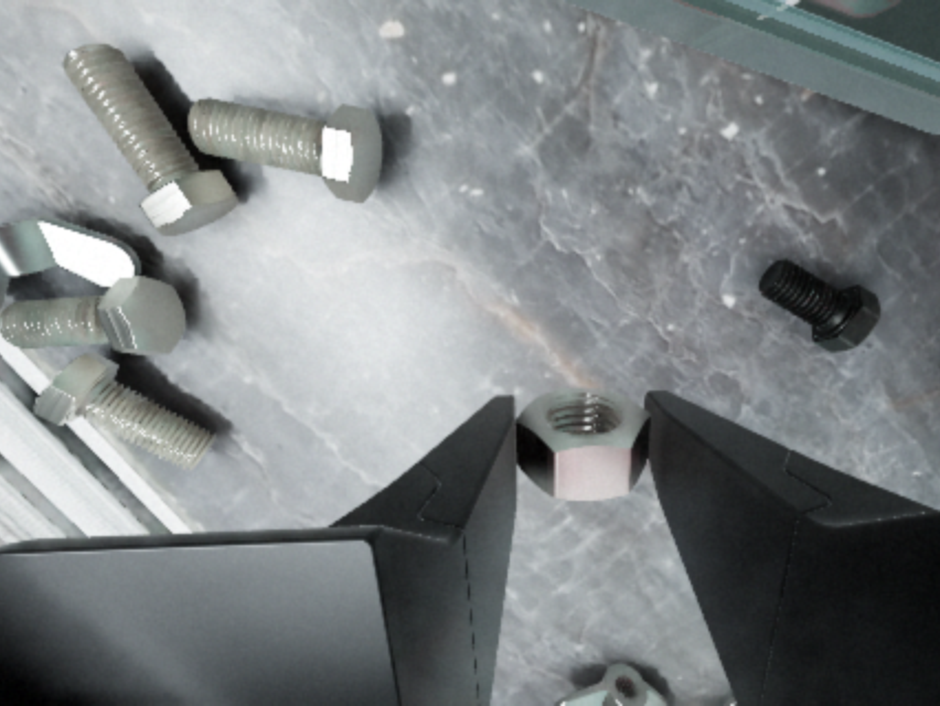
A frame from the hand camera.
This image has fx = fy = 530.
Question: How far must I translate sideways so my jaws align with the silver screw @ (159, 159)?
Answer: I'd say 10.6 centimeters left.

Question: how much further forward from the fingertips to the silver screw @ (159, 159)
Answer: The silver screw @ (159, 159) is 5.9 centimeters ahead.

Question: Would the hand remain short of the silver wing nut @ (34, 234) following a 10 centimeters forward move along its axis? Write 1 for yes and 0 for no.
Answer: 0

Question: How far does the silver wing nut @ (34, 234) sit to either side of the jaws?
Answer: For the silver wing nut @ (34, 234): 14.7 centimeters left.

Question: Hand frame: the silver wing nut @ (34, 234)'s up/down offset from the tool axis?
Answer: About 2.8 centimeters up.

